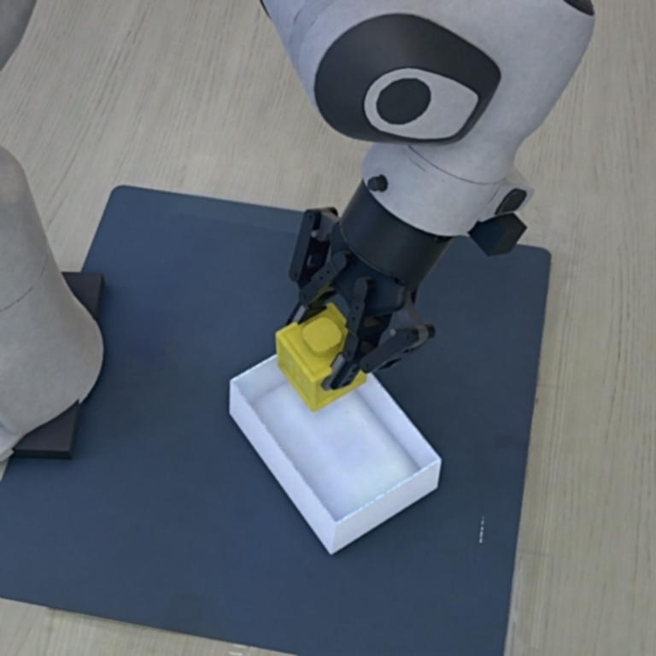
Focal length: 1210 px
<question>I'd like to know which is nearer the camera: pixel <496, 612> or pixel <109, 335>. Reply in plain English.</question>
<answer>pixel <496, 612></answer>
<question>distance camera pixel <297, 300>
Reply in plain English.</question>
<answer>Approximately 102.9cm.</answer>
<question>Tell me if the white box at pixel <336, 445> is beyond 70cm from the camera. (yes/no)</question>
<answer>Yes.</answer>
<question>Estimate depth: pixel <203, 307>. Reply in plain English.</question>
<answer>Approximately 102.5cm.</answer>
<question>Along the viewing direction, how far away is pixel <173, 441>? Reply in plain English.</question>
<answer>That's 95.6cm.</answer>
